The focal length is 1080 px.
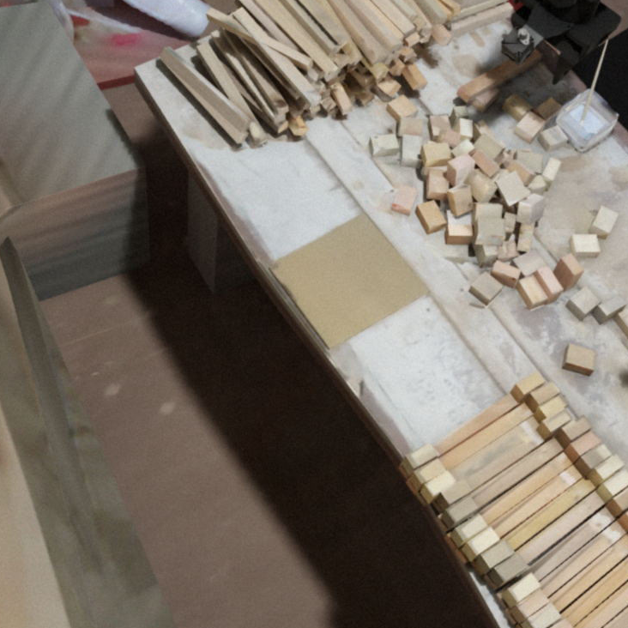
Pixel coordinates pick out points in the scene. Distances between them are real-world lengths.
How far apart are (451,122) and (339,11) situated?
0.19 meters

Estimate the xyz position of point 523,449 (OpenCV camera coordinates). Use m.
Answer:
(0.215, 0.139, 1.108)

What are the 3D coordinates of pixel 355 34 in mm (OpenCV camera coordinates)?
(48, -320, 1237)

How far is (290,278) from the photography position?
46.71 inches

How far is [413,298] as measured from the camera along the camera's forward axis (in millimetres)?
1191

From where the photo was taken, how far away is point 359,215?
123.6 cm

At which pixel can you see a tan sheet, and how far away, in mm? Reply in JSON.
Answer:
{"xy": [350, 264], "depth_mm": 1203}

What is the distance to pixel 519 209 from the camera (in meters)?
1.22

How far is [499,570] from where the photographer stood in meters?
1.02

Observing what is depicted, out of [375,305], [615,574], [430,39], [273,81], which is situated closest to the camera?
[615,574]

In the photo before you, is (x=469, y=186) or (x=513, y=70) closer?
(x=469, y=186)

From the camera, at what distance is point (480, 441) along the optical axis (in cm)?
110.7

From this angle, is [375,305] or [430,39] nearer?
[375,305]

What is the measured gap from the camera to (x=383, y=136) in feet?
4.20

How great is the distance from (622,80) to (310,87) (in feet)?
1.93

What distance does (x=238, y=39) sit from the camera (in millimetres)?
1283

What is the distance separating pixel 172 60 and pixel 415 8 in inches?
11.75

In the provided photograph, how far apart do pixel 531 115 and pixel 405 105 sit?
0.16 m
